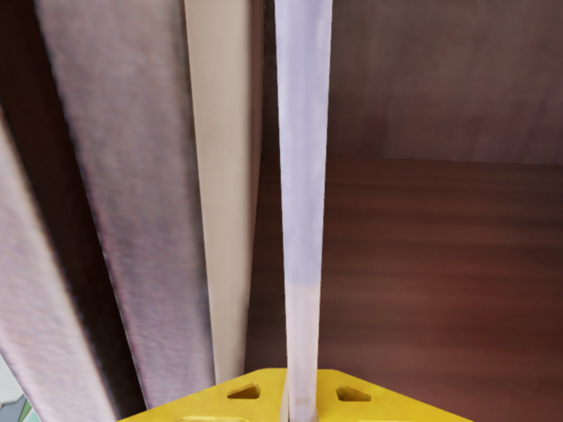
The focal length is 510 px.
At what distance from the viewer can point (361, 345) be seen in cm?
28.4

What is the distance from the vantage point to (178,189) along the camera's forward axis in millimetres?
79

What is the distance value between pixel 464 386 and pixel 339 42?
23.1 centimetres

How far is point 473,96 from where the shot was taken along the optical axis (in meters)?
0.374

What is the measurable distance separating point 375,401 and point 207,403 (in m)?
0.025

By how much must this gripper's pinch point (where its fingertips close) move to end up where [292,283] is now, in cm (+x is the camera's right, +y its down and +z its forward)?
(-0.2, -2.6, -4.4)

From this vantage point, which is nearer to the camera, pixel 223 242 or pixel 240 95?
pixel 223 242

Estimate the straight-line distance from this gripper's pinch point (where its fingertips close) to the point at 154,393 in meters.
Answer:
0.045

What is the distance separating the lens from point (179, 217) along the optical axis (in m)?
0.083

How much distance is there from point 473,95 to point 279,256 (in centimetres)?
18.8

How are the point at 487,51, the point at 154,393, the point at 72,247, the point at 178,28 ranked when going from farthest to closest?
the point at 487,51 > the point at 154,393 > the point at 72,247 > the point at 178,28

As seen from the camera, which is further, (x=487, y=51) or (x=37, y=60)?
(x=487, y=51)

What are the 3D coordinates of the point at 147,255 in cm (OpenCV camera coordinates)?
(-2.4, 0.8, 8.9)

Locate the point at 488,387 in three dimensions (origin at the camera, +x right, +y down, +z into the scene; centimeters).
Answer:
(11.0, 9.3, 26.8)

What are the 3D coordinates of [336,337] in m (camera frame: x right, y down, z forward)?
(0.031, 0.072, 0.287)

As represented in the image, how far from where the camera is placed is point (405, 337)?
11.37 inches

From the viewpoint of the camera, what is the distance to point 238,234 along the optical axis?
0.581ft

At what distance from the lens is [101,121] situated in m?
0.070

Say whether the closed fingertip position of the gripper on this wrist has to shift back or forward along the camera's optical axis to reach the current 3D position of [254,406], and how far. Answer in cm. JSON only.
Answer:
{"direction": "back", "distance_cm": 1.9}

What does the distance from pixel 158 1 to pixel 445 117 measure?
359mm

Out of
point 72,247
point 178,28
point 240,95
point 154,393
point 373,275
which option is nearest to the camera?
point 178,28

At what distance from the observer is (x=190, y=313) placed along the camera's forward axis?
0.328 ft

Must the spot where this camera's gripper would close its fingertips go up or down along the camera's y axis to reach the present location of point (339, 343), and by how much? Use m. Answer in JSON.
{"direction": "down", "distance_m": 0.041}

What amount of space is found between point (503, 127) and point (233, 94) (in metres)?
0.321

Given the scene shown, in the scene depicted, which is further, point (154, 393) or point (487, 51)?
point (487, 51)

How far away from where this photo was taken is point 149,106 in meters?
0.069

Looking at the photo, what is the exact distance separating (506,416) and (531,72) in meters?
0.236
